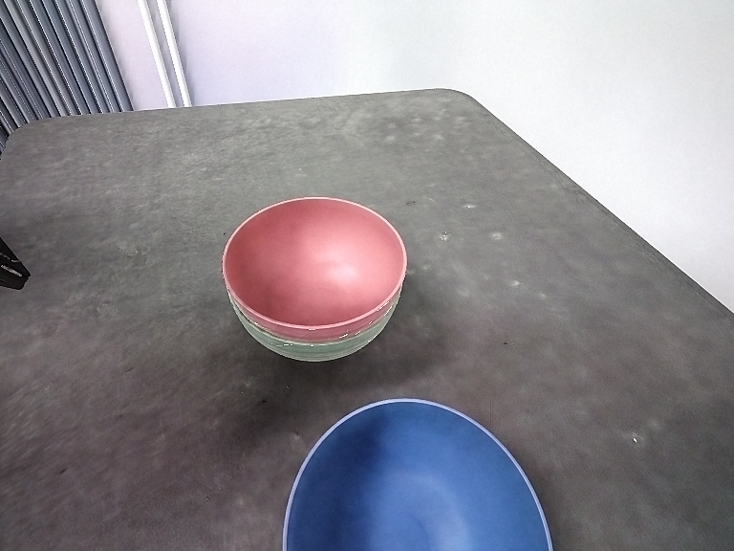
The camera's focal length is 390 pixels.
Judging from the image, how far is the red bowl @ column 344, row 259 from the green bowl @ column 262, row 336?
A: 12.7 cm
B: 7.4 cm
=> A
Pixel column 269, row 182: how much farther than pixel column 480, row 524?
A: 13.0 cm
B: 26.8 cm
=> B
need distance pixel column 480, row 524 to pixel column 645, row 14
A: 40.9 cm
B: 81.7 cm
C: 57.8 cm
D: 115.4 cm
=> C
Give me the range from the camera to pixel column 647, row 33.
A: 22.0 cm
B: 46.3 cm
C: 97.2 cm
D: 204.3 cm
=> B
